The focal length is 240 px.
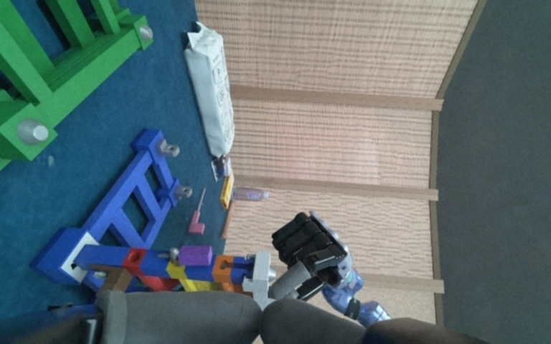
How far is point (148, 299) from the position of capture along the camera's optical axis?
2.44 inches

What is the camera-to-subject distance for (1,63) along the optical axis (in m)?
0.16

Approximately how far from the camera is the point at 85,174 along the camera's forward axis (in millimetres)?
292

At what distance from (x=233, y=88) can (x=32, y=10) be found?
1174mm

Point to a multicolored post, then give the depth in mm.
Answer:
(88, 256), 250 mm

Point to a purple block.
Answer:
(186, 252)

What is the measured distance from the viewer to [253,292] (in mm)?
250

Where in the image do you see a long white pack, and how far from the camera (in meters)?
(204,61), 0.532 meters

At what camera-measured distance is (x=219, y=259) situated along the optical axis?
249 mm

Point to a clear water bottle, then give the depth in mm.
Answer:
[253,196], 1064 mm

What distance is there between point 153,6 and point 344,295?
640 mm

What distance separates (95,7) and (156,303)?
0.32 metres

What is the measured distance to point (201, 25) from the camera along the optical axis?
22.57 inches

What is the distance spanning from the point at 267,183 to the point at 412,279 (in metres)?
0.87

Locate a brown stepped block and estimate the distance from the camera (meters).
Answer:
(121, 276), 0.237 meters

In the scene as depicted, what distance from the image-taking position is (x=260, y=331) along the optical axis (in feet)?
0.24

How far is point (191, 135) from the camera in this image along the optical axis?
23.85 inches

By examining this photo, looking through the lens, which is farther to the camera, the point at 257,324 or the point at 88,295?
the point at 88,295

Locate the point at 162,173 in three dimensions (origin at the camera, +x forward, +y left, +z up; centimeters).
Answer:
(42.4, 19.6, -0.3)

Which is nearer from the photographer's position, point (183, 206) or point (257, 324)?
point (257, 324)

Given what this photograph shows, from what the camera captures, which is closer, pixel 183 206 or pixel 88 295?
pixel 88 295

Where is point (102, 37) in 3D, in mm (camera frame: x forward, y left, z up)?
(264, 188, 146)
